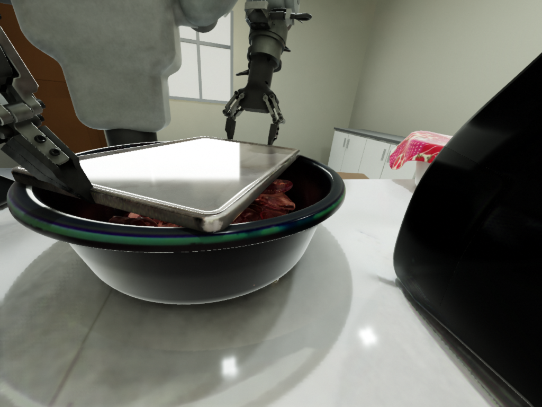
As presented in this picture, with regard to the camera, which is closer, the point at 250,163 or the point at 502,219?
the point at 502,219

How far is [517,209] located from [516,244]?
0.025 m

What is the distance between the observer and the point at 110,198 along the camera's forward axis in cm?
16.2

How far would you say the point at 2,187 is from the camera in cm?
35.5

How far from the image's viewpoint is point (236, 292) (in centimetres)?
21.7

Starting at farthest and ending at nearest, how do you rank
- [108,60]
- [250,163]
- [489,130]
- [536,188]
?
[108,60] → [250,163] → [489,130] → [536,188]

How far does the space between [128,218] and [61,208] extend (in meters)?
0.069

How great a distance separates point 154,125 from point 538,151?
68.7 cm

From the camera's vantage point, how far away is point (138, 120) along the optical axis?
0.552 meters

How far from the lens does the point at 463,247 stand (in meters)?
0.179

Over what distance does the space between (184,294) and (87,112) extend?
58.8cm

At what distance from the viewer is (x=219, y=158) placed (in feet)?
0.996

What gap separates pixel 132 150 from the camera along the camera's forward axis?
299mm

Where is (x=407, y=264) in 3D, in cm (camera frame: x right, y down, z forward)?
(16.3, 7.3, 24.6)

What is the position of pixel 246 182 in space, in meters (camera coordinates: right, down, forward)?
(-0.026, -0.023, 0.220)

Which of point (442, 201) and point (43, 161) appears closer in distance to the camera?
point (43, 161)

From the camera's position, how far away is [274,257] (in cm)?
21.0

